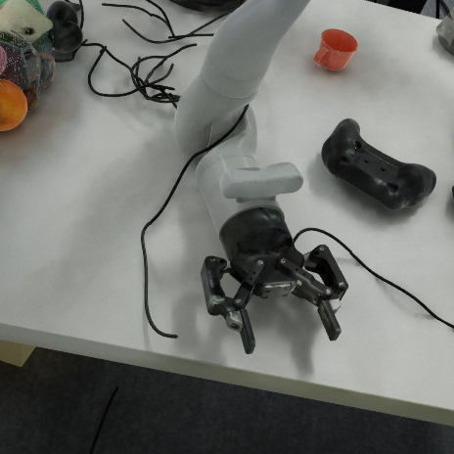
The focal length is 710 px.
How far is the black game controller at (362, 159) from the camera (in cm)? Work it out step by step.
Real size ≈ 14.3 cm
Edge pixels: (328, 137), (423, 199)
Apparent size = √((423 - 328)² + (199 - 137)²) = 113 px
Distance = focal length × real size / apparent size = 710 × 14.3 / 113 = 89.8 cm
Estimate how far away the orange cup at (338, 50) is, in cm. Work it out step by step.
Real size ≈ 5.3 cm
Edge pixels: (318, 44), (352, 55)
Apparent size = √((352 - 318)² + (55 - 44)²) = 36 px
Distance = focal length × real size / apparent size = 710 × 5.3 / 36 = 104.5 cm
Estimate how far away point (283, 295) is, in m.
0.74
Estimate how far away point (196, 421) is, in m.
1.44
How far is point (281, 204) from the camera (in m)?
0.87
